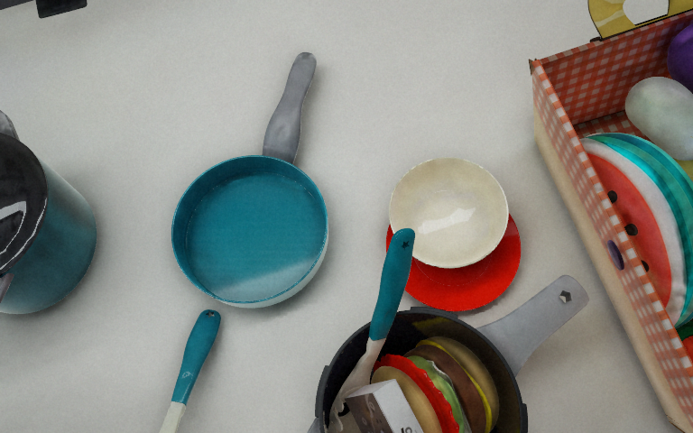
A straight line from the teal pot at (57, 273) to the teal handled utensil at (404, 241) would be 10.1 inches long.
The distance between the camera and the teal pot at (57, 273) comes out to 16.5 inches.
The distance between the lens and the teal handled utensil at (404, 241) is 12.6 inches.
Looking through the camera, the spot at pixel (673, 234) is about 13.6 inches away.
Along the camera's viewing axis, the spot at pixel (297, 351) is 16.9 inches out.
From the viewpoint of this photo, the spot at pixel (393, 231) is 16.3 inches away.
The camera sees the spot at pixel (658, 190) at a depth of 13.8 inches.
